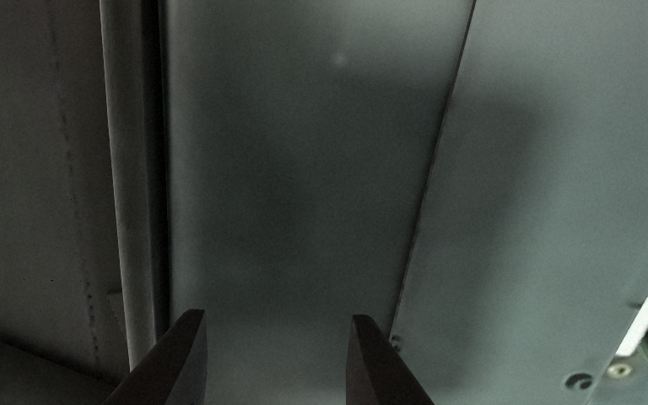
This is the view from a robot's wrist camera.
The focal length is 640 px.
| depth of the surface at (448, 273) | 12 cm |
| farther item, the surface at (429, 357) vs the surface at (208, 87) | the surface at (429, 357) |
| further back: the surface at (134, 304) or the surface at (321, 19) | the surface at (134, 304) |
